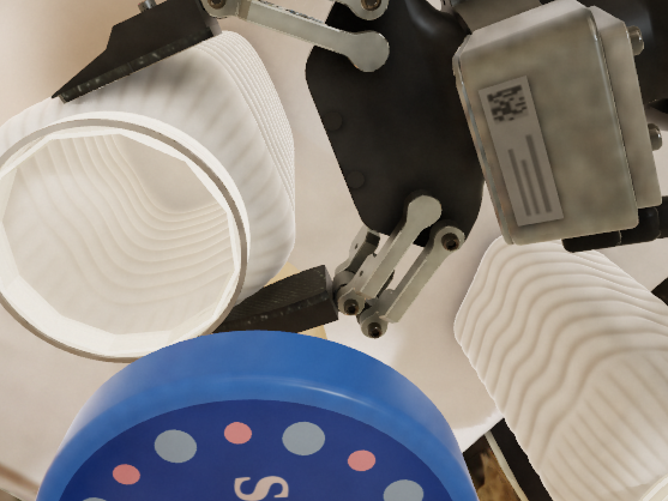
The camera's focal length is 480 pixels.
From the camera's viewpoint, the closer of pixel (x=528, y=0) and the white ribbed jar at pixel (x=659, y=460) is pixel (x=528, y=0).
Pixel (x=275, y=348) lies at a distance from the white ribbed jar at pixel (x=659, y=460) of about 22.8 centimeters.
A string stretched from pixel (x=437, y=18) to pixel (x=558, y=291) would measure 22.7 centimeters.
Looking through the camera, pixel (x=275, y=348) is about 8.7 centimeters away.
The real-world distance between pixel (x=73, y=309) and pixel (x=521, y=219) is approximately 18.0 centimeters.
